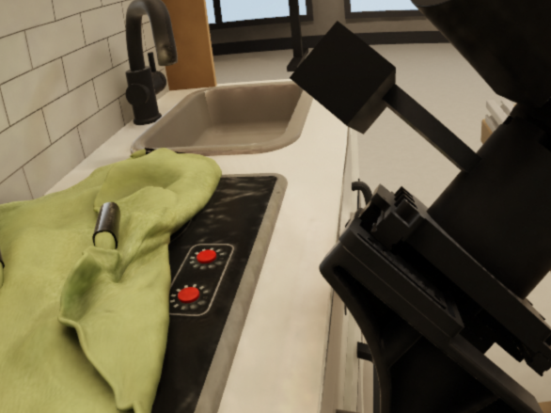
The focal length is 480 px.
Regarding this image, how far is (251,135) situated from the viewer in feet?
2.17

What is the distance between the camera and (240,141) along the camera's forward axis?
0.65m

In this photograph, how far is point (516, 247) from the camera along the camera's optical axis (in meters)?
0.16

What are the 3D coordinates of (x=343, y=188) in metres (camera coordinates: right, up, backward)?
(0.040, 0.011, -0.283)

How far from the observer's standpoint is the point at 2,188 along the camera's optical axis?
1.188 ft

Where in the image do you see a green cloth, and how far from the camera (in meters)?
(81, 325), 0.212 meters

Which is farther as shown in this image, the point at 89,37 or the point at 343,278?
the point at 89,37

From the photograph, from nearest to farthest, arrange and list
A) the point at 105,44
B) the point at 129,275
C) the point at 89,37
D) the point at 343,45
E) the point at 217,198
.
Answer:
the point at 343,45 < the point at 129,275 < the point at 217,198 < the point at 89,37 < the point at 105,44

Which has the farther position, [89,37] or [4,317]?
[89,37]

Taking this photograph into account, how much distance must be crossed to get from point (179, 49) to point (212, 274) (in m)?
0.49

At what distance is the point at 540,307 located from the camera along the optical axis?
90.7 centimetres

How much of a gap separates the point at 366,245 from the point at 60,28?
42.2cm

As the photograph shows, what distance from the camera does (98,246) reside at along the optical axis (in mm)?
264

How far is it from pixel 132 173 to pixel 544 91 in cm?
30.1

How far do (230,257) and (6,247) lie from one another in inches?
6.42

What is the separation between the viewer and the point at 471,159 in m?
0.18

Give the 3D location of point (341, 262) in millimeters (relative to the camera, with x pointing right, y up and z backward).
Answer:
(21, -17, -148)

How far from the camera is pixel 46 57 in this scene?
1.355 ft
